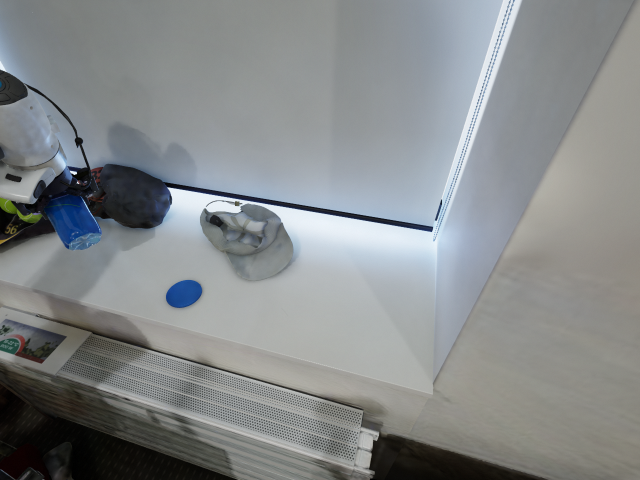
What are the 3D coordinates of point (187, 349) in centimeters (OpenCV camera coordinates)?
(-32.1, 26.5, 82.2)

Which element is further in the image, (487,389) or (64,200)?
(64,200)

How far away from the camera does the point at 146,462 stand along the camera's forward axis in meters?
1.203

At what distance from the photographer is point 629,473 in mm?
651

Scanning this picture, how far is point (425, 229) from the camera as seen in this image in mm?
898

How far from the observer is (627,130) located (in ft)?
0.937

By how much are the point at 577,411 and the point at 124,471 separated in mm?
1377

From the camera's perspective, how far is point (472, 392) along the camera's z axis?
61.2cm

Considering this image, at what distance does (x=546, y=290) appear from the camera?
417mm

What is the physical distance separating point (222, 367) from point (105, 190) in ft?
1.957

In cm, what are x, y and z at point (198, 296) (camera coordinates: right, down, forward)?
(-27.8, 13.0, 77.3)

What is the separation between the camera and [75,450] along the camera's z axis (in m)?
1.228

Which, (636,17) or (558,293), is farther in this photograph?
(558,293)

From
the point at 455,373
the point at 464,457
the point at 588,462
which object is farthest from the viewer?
the point at 464,457

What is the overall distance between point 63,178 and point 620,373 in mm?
967

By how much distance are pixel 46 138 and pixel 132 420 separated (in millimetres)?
756

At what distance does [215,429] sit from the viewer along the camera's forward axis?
0.761 meters
